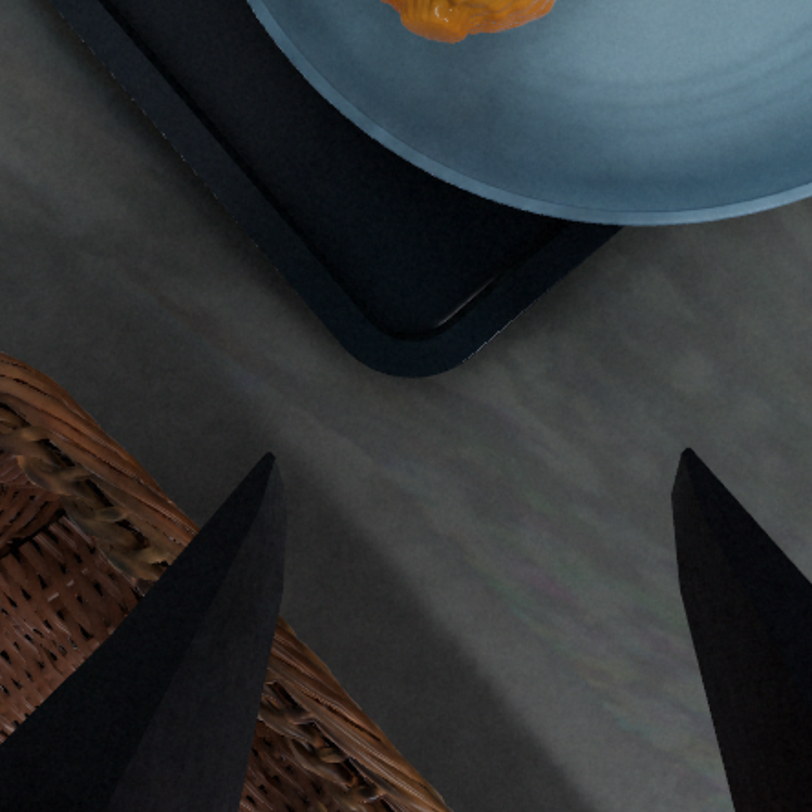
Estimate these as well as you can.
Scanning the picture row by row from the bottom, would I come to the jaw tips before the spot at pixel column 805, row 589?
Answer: Nope.
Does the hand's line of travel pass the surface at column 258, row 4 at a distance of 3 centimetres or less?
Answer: Nope.
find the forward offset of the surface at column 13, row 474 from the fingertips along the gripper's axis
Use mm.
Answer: Around 48 millimetres.
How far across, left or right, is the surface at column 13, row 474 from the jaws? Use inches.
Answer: Left: 4.4 inches.
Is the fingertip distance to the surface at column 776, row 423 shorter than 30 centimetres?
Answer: Yep.
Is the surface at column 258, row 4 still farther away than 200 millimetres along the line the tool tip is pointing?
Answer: Nope.
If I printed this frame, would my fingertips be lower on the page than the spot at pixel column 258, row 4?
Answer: Yep.
